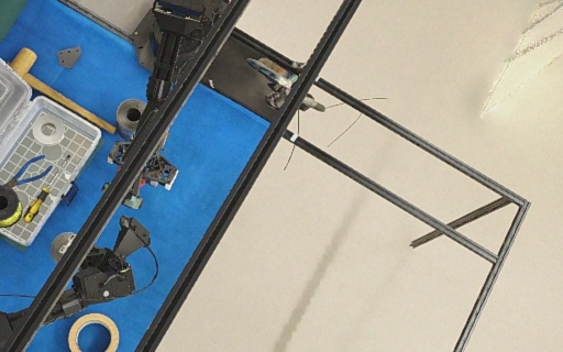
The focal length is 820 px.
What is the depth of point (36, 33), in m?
2.010
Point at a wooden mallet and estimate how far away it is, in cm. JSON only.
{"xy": [28, 54], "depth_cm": 195.1}
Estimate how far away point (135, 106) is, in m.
1.928
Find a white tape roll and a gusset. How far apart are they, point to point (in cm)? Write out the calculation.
White tape roll: at (55, 139), depth ≈ 193.1 cm
Gusset: at (72, 57), depth ≈ 200.8 cm
Offset in the image plane ≈ 20.5 cm
Depth offset = 200.8 - 193.1 = 7.7 cm
Straight-line distance = sqrt(offset in the image plane^2 + depth offset^2) = sqrt(20.5^2 + 7.7^2) = 21.9 cm
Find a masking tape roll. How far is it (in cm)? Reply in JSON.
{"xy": [100, 317], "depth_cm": 182.4}
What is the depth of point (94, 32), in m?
2.036
